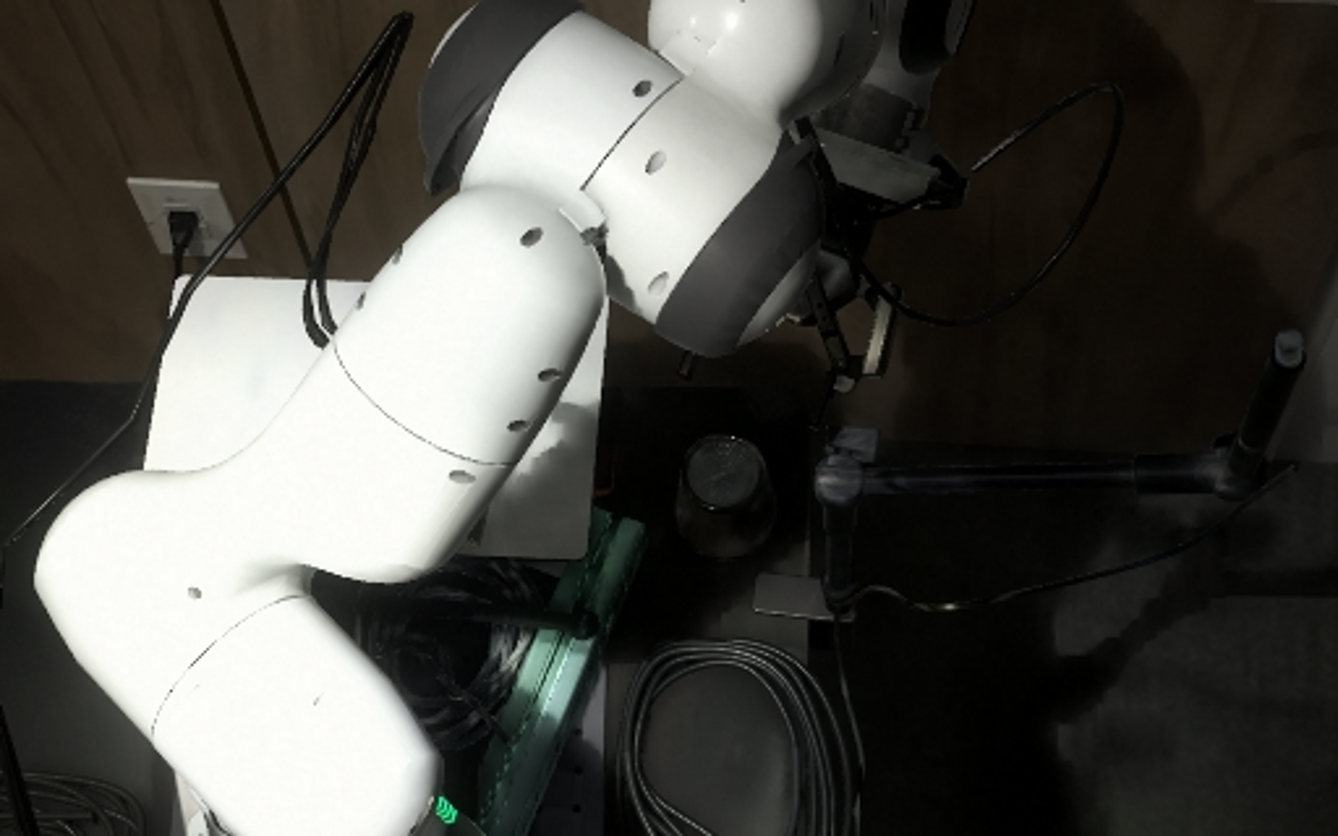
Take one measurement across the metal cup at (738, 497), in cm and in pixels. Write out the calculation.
Physical size ≈ 7.0 cm
Opposite edges: (677, 497), (778, 497)
Apparent size = 778 − 677 = 101 px
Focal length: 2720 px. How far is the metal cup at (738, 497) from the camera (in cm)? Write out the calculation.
Distance from the camera = focal length × physical size / apparent size = 2720 × 7.0 / 101 = 188.5 cm
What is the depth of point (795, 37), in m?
1.34
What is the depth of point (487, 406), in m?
1.27
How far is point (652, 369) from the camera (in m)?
2.70
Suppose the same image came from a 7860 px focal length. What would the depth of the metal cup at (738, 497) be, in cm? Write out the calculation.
Distance from the camera = focal length × physical size / apparent size = 7860 × 7.0 / 101 = 544.8 cm
